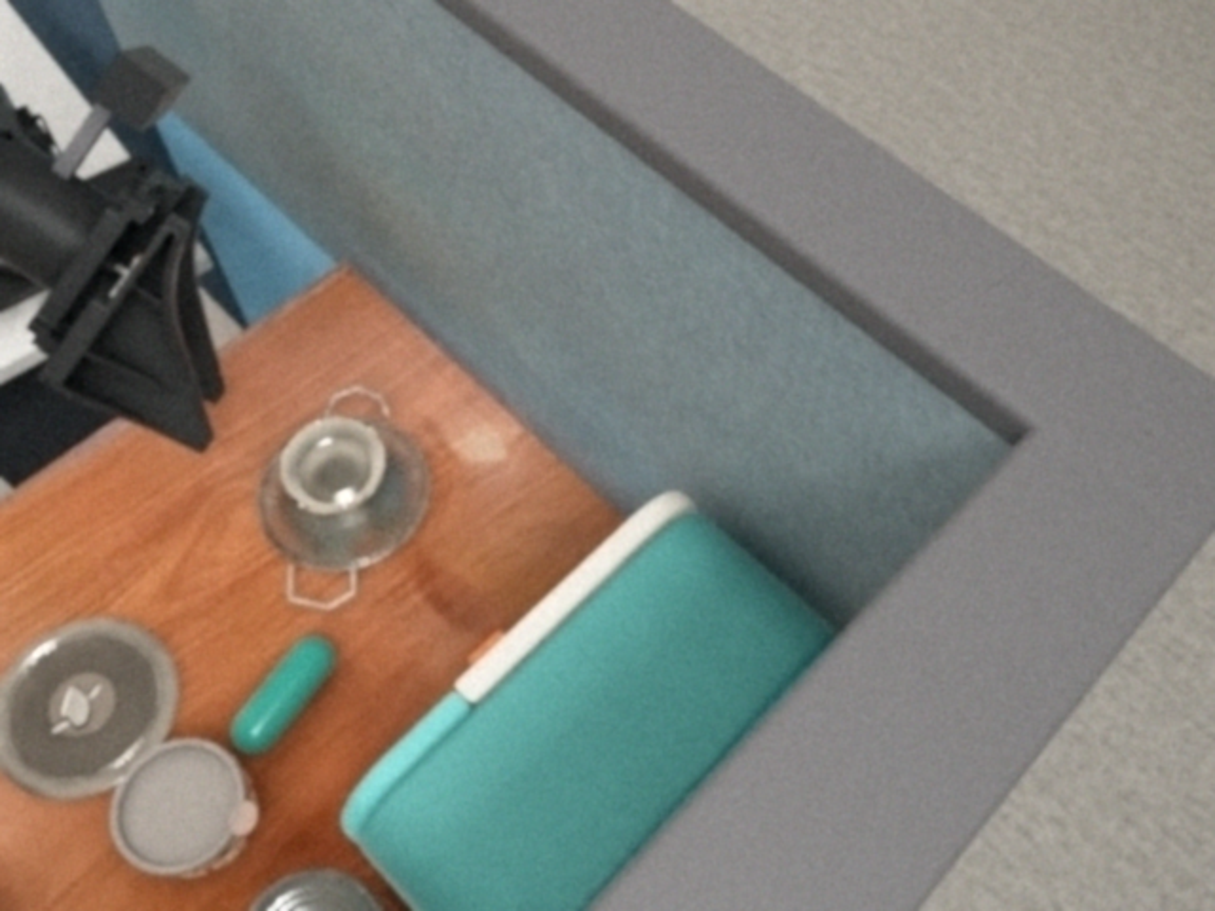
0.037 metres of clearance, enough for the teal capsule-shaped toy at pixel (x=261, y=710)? Yes.
